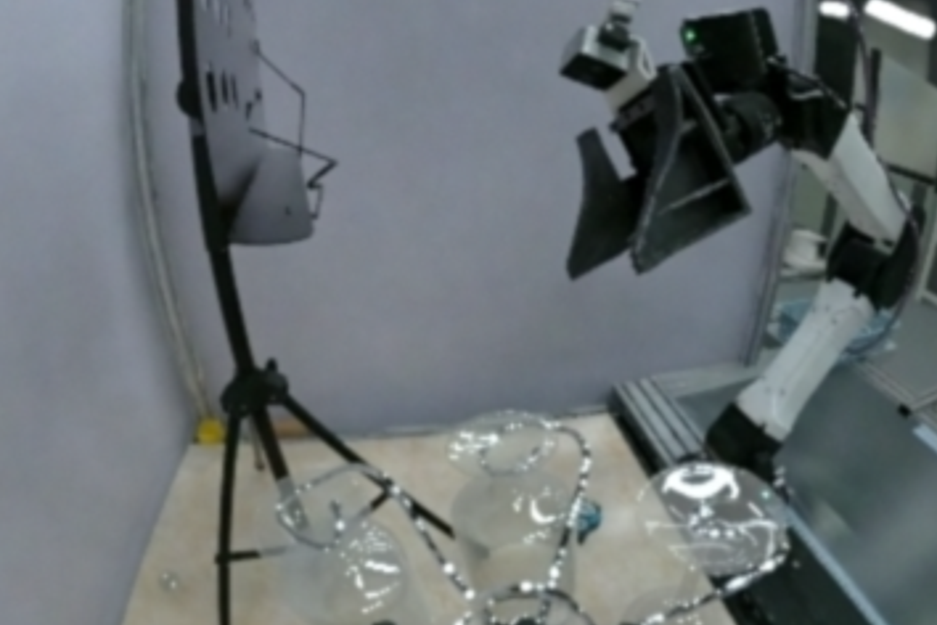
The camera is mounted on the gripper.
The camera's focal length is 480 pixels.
**Question:** In gripper-forward terms, how far away is the clear wine glass at (350, 581) from the tips? (in centimeters)
**Answer:** 5.8

**Question:** By how much should the gripper move forward to bring its tips level with the black music stand at (263, 223)? (in centimeters)
**Answer:** 11.9

**Question:** Would the gripper have to move left or right to meet the black music stand at (263, 223)?
**Answer:** left

**Question:** What distance along the pointing axis separates the jaws from the surface at (226, 289)? (in centimeters)
**Answer:** 24.2

**Question:** For the fingertips to meet the surface at (623, 186), what sideways, vertical and forward/back shift is required? (in centimeters) Count right and down and forward as positive.
**Answer:** (7.3, -5.8, 31.4)

**Question:** aligned with the clear wine glass at (350, 581) within 5 cm?
**Answer:** no

**Question:** Is the surface at (594, 610) inside 100 cm of the manipulator's finger tips?
**Answer:** yes

**Question:** Give me the side offset to the surface at (226, 289), measured from the fingertips. (in centimeters) Use signs: + is right.
**Answer:** -24.1

